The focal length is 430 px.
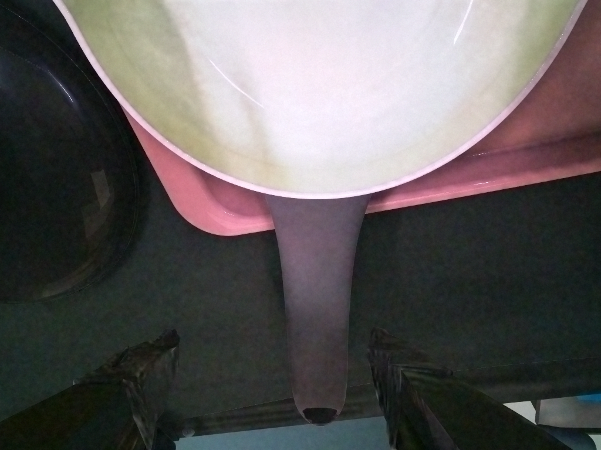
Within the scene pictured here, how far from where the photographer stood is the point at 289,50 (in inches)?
4.93

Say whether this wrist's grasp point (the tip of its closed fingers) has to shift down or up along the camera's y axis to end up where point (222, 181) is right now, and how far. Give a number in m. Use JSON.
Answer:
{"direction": "up", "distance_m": 0.048}

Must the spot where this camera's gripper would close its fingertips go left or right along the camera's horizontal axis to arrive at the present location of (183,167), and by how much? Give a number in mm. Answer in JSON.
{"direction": "left", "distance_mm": 29}

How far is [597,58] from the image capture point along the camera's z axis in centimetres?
12.9

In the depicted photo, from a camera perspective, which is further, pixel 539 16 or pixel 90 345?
pixel 90 345

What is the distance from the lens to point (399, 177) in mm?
114

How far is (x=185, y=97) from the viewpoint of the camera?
123mm

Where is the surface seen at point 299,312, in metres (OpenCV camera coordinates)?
(0.000, 0.027, 0.133)

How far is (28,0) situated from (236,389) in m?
0.17

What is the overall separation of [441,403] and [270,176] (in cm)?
7.0

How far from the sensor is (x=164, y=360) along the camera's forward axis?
0.371ft

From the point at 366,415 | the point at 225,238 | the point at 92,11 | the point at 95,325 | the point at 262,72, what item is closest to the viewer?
the point at 92,11

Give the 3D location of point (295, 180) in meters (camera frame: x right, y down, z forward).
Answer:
(-0.001, -0.013, 0.121)

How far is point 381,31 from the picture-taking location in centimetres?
12.2

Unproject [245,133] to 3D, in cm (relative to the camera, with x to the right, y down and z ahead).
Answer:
(-1.7, -2.7, 13.0)

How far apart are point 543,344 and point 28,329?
22.3cm

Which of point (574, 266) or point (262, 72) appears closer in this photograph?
point (262, 72)

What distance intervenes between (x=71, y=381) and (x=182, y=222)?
0.351ft

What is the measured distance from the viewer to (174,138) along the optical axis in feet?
0.37

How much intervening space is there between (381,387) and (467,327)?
8.4cm

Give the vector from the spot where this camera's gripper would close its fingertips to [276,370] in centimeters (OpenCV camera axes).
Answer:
(-0.3, 3.3, 6.9)

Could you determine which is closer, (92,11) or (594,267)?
(92,11)

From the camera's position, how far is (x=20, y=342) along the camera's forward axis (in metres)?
0.19

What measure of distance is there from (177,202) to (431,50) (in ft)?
0.30

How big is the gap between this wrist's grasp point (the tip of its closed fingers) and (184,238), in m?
0.06

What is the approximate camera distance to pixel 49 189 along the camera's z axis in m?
0.14

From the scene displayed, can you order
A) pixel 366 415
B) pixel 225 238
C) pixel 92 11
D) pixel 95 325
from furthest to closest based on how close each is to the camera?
1. pixel 366 415
2. pixel 95 325
3. pixel 225 238
4. pixel 92 11
